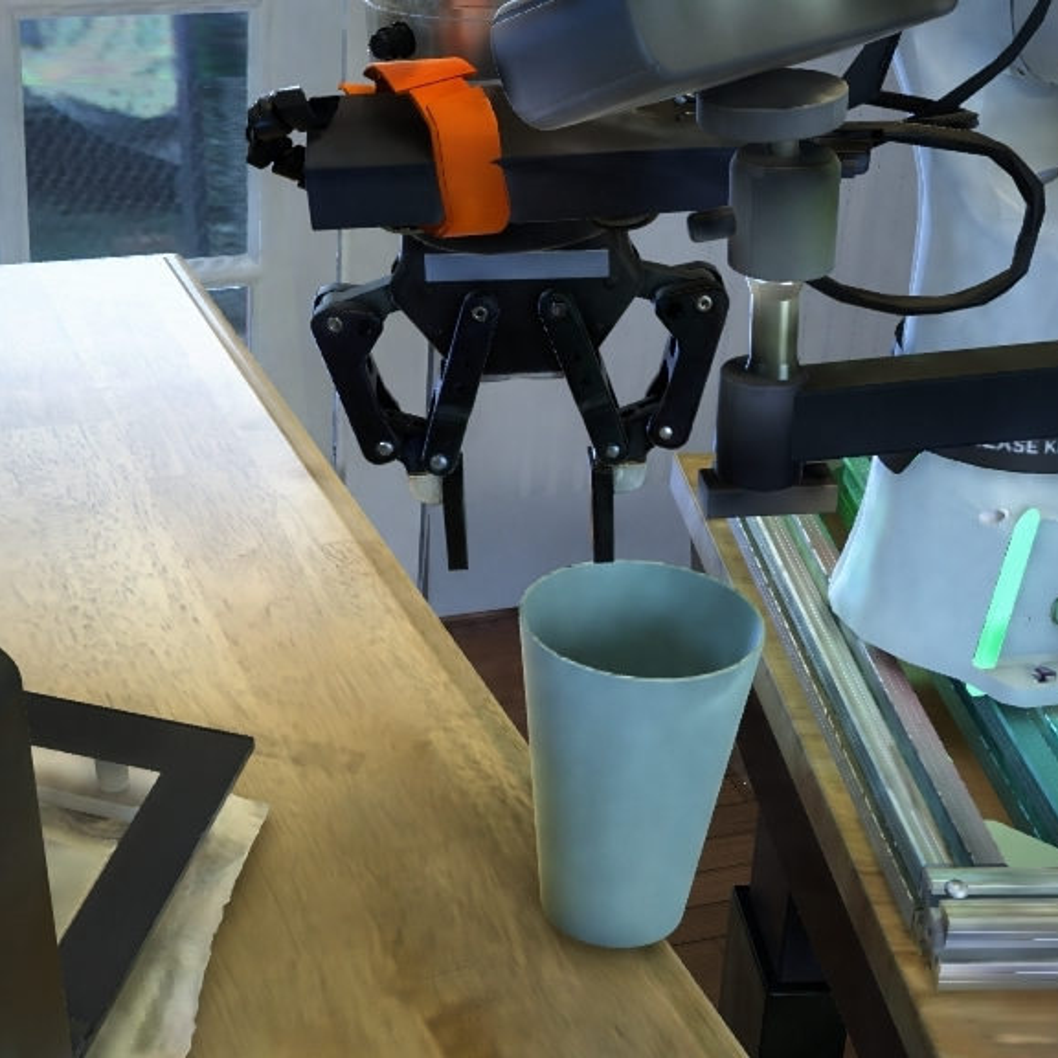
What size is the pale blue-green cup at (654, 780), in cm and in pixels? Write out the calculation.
True size ≈ 14.3 cm
Endpoints: (637, 560), (666, 936)
Apparent size = √((666 − 637)² + (936 − 560)²) = 377 px
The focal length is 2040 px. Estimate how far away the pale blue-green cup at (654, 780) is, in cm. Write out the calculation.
Distance from the camera = focal length × true size / apparent size = 2040 × 14.3 / 377 = 77.4 cm
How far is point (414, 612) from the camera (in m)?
1.003
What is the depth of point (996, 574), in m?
0.977
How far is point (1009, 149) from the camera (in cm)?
57.6
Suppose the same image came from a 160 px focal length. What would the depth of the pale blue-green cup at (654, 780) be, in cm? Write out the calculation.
Distance from the camera = focal length × true size / apparent size = 160 × 14.3 / 377 = 6.1 cm
